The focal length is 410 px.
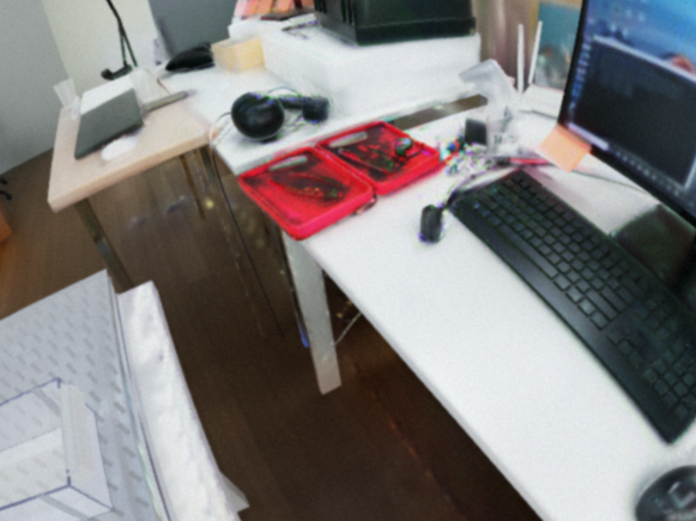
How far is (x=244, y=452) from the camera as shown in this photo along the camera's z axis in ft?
3.358

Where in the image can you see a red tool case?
[288, 197]

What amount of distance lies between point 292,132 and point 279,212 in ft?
0.999

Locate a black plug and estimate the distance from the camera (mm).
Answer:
(433, 232), 522 mm

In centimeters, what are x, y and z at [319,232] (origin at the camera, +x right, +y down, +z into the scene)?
(-4.0, -3.8, 56.7)

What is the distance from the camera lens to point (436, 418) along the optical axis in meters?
1.067

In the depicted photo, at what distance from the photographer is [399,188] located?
24.90 inches

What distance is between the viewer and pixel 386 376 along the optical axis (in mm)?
1183

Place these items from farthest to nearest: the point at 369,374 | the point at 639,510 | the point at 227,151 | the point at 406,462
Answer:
the point at 369,374 → the point at 406,462 → the point at 227,151 → the point at 639,510

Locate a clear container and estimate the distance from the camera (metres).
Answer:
(12, 452), 0.268 metres

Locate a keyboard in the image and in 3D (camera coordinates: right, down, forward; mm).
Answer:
(682, 353), at (378, 101, 347)

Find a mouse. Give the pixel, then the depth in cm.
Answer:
(673,489), 23.0 cm

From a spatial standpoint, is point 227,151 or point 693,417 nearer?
point 693,417

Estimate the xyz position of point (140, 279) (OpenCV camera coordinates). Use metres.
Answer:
(-0.874, 0.080, 1.581)

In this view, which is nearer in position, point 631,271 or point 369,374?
point 631,271

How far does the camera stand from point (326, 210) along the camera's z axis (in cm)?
58.4

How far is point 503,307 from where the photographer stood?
0.444 meters

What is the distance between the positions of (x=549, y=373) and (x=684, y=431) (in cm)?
16.8

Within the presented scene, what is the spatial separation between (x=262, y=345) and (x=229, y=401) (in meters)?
0.226

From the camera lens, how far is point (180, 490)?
30.8cm

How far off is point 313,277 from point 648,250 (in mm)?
626

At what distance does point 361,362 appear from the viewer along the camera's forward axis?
1.228 metres
